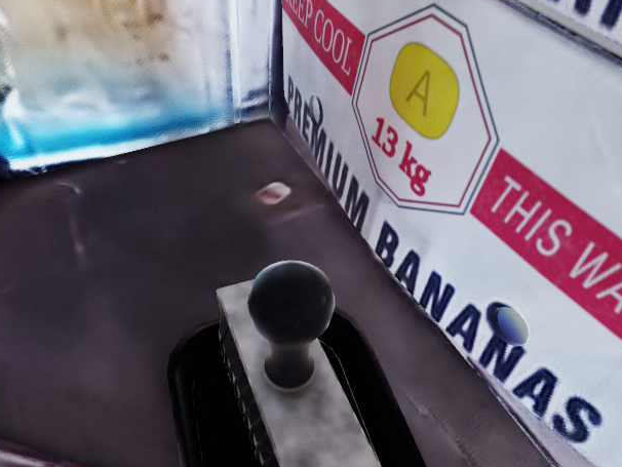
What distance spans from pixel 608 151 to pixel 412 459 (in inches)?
7.74

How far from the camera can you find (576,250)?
0.297 meters

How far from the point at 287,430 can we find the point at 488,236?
0.187 meters

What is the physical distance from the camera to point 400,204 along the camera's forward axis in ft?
1.372

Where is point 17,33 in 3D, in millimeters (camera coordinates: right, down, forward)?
(-247, -169, 467)

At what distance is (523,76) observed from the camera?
0.985 ft

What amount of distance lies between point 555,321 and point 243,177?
35.0 centimetres

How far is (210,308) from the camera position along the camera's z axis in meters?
0.446

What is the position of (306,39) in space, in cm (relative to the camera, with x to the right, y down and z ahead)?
(-0.4, -17.9, 50.9)

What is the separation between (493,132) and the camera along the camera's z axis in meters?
0.326

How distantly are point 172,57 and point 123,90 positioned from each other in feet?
0.193

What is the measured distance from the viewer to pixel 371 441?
1.143 ft

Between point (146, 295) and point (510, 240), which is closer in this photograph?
point (510, 240)

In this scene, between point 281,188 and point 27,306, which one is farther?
point 281,188

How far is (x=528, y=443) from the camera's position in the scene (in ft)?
1.222

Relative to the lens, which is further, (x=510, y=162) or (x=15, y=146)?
(x=15, y=146)

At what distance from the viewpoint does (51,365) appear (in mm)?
401
